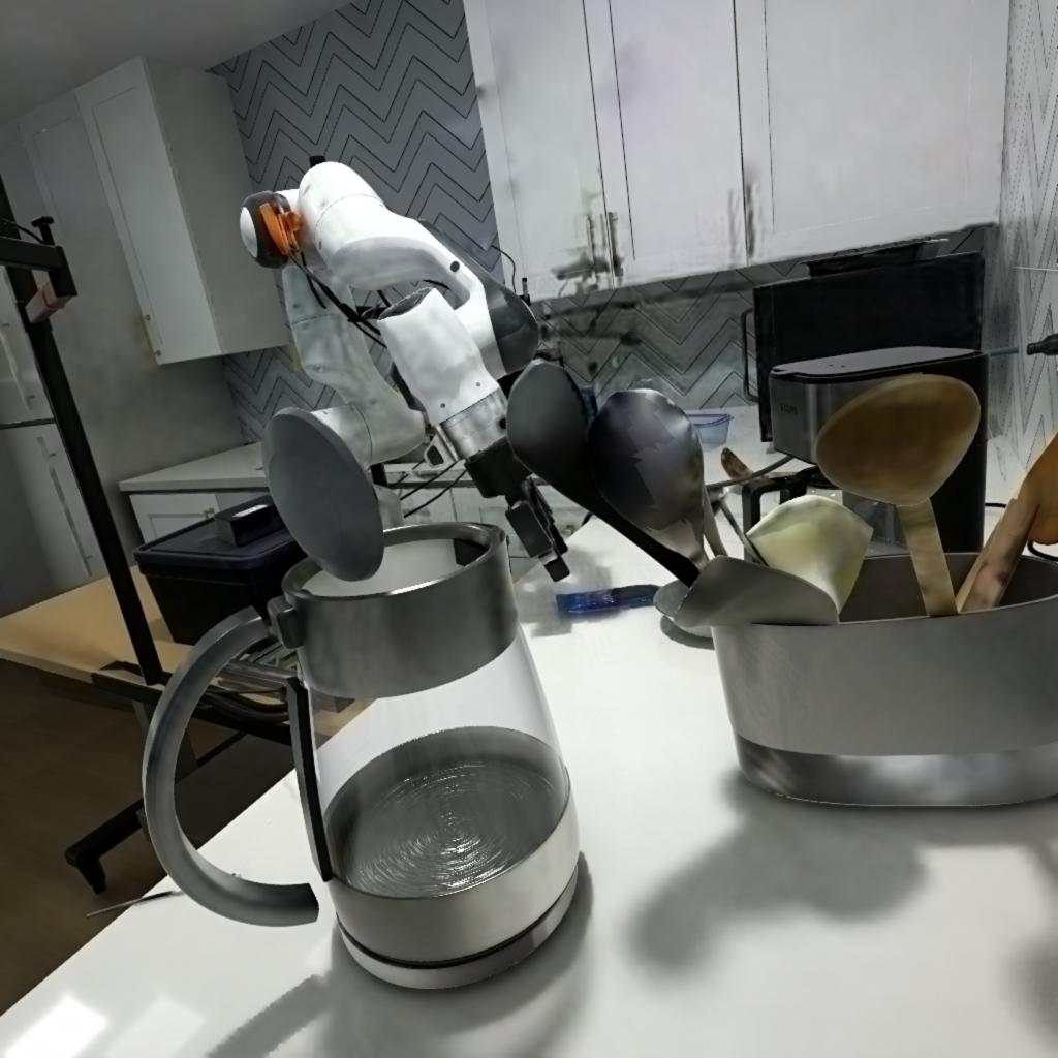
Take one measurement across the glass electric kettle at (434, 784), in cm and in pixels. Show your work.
Physical size ≈ 24.9 cm
Endpoints: (375, 491), (469, 958)
Size in the image = √((469 - 375)² + (958 - 491)²) = 476 px
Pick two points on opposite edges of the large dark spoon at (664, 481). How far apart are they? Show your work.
Physical size ≈ 6.6 cm
Endpoints: (596, 485), (703, 479)
Size in the image = √((703 - 596)² + (485 - 479)²) = 107 px
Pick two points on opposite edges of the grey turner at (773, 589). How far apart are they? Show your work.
Physical size ≈ 7.3 cm
Endpoints: (688, 592), (820, 588)
Size in the image = √((820 - 688)² + (592 - 588)²) = 132 px
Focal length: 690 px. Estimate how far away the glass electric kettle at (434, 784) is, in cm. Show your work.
Distance from the camera = focal length × physical size / size in the image = 690 × 24.9 / 476 = 36.1 cm
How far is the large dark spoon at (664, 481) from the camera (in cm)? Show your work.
Distance from the camera = focal length × physical size / size in the image = 690 × 6.6 / 107 = 42.6 cm
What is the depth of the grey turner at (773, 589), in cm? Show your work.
Distance from the camera = focal length × physical size / size in the image = 690 × 7.3 / 132 = 38.2 cm
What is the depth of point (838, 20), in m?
1.372
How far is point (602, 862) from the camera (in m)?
0.448
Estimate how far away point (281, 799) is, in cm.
56.1
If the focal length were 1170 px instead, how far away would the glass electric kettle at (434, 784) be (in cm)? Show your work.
Distance from the camera = focal length × physical size / size in the image = 1170 × 24.9 / 476 = 61.2 cm
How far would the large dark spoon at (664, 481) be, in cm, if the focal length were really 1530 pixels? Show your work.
Distance from the camera = focal length × physical size / size in the image = 1530 × 6.6 / 107 = 94.4 cm
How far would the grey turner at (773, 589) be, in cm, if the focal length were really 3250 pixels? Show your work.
Distance from the camera = focal length × physical size / size in the image = 3250 × 7.3 / 132 = 179.7 cm
